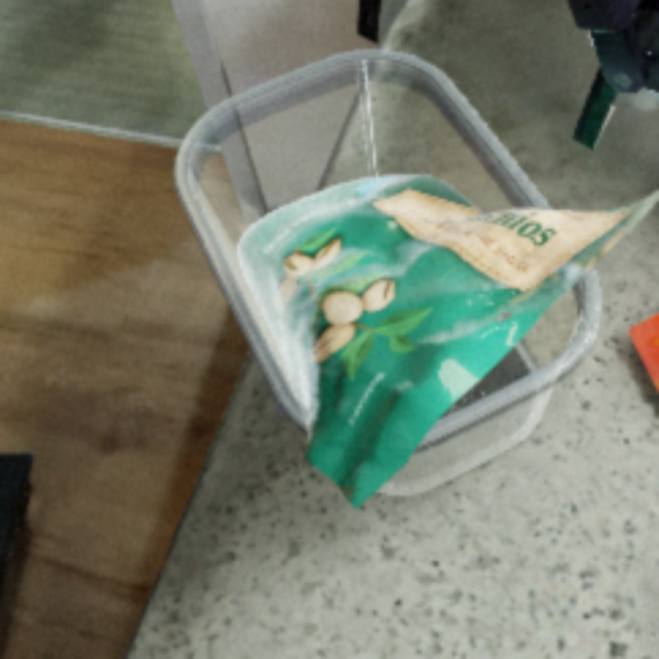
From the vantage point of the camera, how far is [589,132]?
32.0cm

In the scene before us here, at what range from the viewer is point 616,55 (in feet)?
0.92

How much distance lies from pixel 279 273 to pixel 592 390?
5.74 inches

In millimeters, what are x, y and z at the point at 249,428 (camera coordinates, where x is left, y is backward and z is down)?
(35, -496, 43)

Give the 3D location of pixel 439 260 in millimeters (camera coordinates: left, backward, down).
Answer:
(-40, -405, -25)

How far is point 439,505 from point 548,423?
0.193ft

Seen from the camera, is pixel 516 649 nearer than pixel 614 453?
Yes

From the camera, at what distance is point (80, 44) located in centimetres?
192.8

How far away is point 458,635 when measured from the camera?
436 millimetres

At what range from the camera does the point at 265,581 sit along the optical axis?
0.46m

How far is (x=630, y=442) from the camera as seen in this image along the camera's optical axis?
1.532ft

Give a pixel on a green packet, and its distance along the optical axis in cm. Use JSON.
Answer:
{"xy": [412, 265], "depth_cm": 40.7}

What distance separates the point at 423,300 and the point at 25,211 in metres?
1.46

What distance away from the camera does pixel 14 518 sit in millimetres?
1325

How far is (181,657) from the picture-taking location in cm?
44.8

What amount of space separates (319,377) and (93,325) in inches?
49.72
